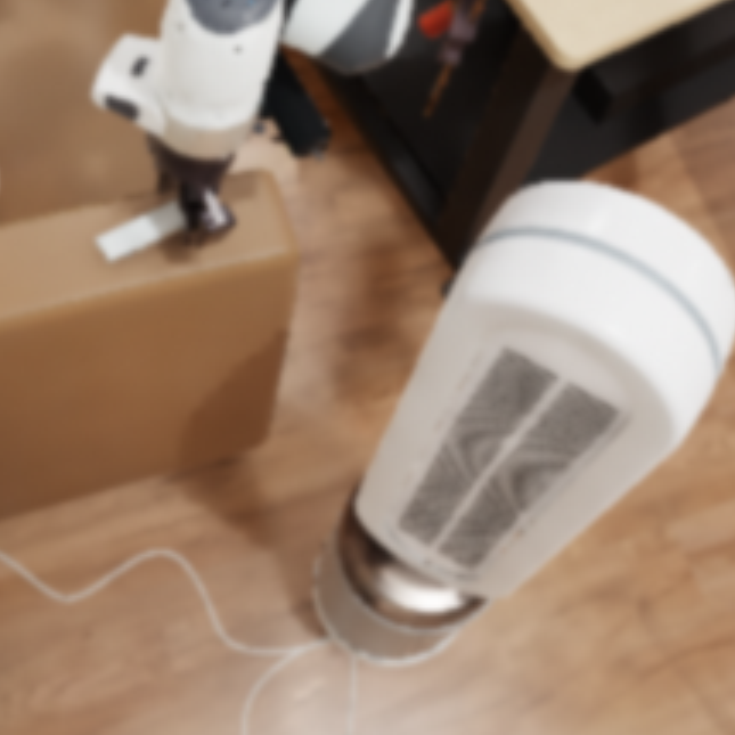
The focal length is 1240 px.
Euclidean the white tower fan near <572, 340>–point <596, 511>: 26.5 centimetres
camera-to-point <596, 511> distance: 107.3 centimetres
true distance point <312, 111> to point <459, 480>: 38.8 centimetres
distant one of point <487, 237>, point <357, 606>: point <357, 606>
